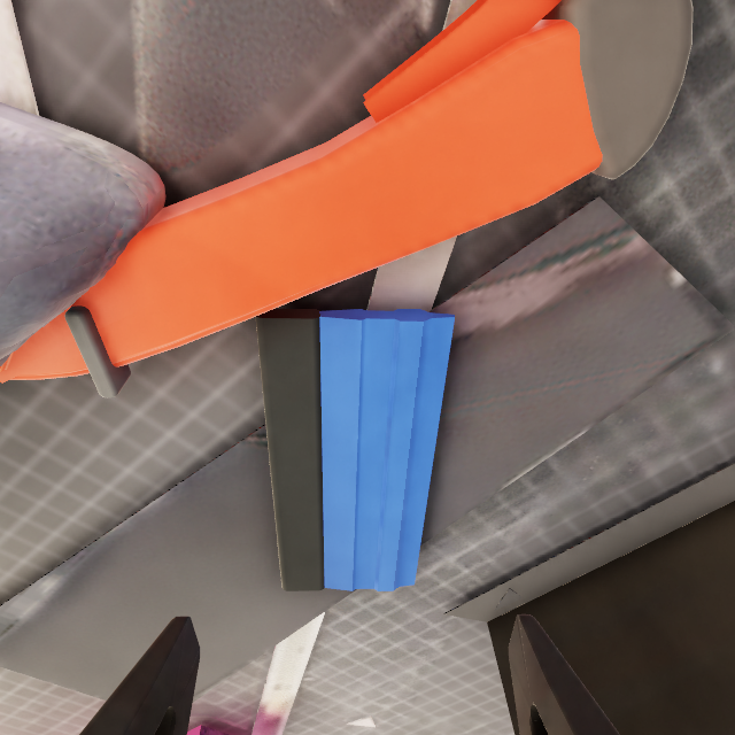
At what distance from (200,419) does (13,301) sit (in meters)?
0.064

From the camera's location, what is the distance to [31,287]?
3.04 inches

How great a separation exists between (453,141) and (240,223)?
1.45 inches

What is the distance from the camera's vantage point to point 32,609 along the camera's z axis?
6.80 inches

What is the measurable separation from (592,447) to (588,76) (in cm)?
10.1

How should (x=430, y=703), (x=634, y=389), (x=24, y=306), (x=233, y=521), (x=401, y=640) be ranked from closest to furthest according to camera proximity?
(x=24, y=306)
(x=634, y=389)
(x=233, y=521)
(x=401, y=640)
(x=430, y=703)

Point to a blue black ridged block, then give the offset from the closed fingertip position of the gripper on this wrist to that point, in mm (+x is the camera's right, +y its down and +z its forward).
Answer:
(386, 392), offset (7, -50, 11)

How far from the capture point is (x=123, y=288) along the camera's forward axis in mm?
93

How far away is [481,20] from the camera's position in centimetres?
7.4

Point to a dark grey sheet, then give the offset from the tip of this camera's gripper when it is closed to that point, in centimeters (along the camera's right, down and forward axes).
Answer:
(588, 309), offset (5.2, -6.9, 0.7)

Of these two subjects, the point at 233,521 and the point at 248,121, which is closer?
the point at 248,121

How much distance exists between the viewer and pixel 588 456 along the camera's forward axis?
148 millimetres

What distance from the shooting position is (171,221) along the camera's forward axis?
3.45 inches

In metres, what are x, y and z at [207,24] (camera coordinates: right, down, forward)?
(-0.027, -0.058, 0.086)

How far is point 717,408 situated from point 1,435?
19.1 cm

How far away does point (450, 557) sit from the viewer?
0.173 m

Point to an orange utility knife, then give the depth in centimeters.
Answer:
[439,121], 7.8 centimeters

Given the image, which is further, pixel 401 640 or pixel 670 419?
pixel 401 640

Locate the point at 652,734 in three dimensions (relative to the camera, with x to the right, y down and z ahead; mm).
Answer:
(75, 96, 135)

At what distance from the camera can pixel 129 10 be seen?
85 mm
